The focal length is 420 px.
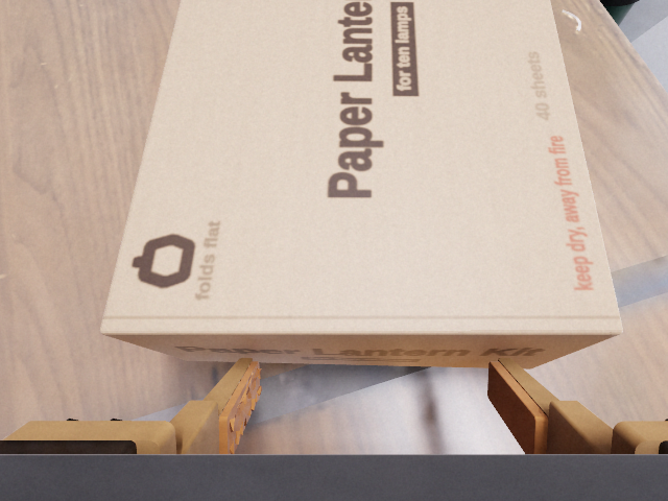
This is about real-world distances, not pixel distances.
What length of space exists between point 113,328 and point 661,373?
23.2 centimetres

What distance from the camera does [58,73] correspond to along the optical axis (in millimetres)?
273

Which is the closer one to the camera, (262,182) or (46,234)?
(262,182)

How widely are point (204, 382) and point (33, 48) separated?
0.248 metres

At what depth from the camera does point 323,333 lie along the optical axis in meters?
0.112

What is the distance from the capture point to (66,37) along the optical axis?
285mm

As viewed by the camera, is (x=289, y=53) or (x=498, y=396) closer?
(x=498, y=396)

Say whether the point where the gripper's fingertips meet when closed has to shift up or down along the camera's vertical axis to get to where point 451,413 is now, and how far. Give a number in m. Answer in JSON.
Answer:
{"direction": "down", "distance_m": 0.034}

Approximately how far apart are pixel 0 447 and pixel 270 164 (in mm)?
91

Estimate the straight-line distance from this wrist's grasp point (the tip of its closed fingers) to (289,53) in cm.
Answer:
11.4

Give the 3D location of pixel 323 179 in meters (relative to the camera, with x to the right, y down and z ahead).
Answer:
(-0.003, -0.022, 0.129)

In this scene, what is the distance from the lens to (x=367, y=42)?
0.149 metres

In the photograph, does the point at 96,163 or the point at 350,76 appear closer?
the point at 350,76

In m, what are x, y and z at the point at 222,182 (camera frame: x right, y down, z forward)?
(-0.034, -0.021, 0.129)

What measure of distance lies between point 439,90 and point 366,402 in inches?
5.40

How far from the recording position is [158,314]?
114 mm

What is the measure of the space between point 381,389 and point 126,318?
0.123m

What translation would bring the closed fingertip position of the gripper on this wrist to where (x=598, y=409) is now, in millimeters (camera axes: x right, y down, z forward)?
(109, 32, 55)

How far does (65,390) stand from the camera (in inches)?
7.96

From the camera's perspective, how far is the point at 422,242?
0.394 feet

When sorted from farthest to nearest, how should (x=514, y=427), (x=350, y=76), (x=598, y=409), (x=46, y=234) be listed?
(x=46, y=234) > (x=598, y=409) > (x=350, y=76) > (x=514, y=427)

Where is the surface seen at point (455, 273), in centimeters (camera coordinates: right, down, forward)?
(3.4, 0.7, 11.6)

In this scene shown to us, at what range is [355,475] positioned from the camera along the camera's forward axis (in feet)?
0.180

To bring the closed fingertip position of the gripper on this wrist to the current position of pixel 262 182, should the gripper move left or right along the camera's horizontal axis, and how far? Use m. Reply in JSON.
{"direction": "left", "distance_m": 0.035}

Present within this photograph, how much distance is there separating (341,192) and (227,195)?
3.4cm

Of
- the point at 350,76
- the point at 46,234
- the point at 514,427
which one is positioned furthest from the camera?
the point at 46,234

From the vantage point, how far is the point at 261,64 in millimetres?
147
